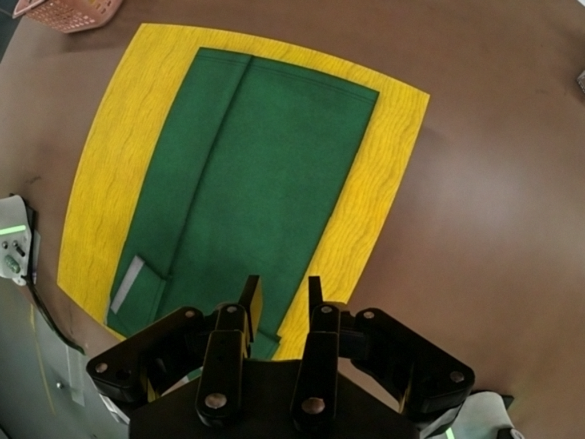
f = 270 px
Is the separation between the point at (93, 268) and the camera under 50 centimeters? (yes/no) Yes.
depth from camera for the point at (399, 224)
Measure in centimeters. 33.7
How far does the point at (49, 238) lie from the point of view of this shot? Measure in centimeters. 43.1
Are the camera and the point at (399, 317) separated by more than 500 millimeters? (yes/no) No.
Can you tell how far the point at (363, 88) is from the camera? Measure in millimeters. 263
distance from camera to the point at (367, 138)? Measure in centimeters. 26.9
